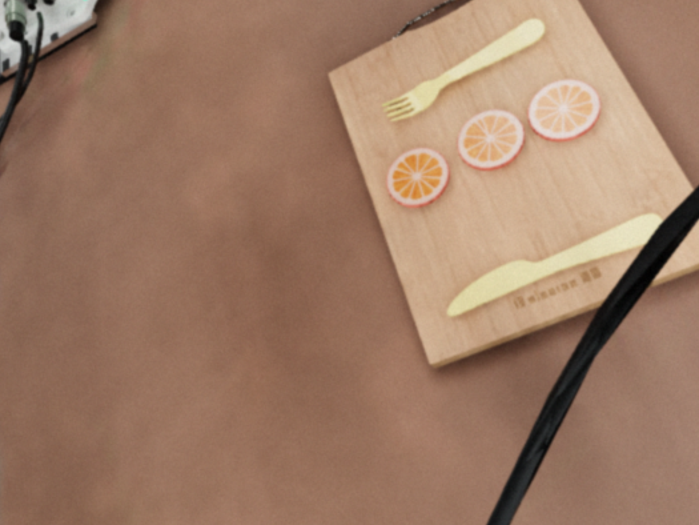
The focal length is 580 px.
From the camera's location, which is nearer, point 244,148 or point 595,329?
point 595,329

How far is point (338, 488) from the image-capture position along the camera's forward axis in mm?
481

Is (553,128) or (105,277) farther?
(105,277)

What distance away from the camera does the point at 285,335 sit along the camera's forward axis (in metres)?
0.550

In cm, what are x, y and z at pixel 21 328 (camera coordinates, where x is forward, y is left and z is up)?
(67.5, 38.3, -7.8)

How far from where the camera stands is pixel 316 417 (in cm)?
51.0

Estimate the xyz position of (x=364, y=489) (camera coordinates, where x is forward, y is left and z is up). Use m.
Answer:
(0.473, -0.012, -0.190)

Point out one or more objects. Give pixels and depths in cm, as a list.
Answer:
- yellow fork (509,47): 54.6 cm
- wooden cutting board (630,176): 47.0 cm
- orange slice (566,108): 50.5 cm
- yellow knife (614,239): 45.4 cm

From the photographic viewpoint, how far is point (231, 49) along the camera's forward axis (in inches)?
27.83

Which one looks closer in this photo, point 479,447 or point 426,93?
point 479,447

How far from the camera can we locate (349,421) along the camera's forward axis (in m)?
0.498

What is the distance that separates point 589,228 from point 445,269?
118 mm

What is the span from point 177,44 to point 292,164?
260mm

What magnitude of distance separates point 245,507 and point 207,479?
0.049 meters

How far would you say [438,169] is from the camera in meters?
0.528

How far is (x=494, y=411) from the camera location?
459 mm

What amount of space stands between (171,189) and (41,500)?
356 millimetres

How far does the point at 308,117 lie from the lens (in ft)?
2.069
